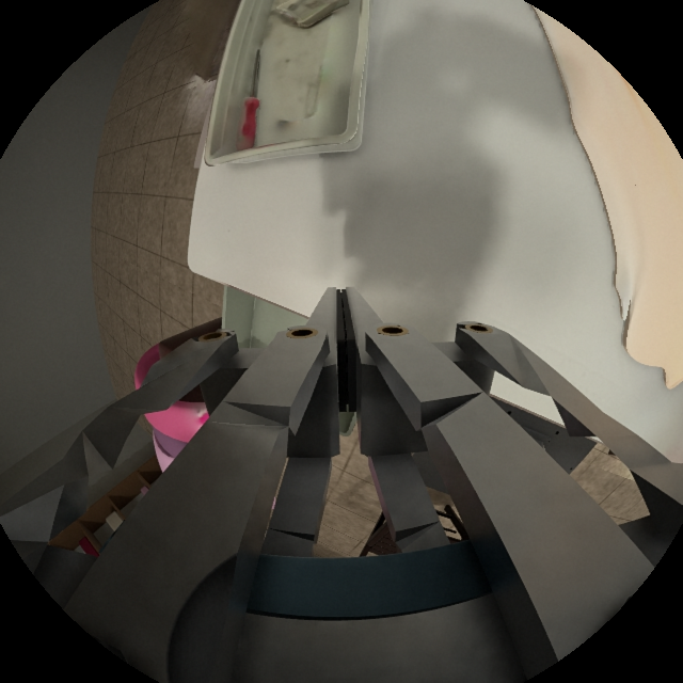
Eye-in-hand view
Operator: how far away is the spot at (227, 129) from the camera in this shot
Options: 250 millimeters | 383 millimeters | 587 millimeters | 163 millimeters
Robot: 163 millimeters
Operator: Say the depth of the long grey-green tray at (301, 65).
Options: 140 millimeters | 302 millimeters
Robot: 140 millimeters
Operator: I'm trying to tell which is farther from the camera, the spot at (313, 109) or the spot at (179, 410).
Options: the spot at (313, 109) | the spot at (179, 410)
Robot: the spot at (179, 410)
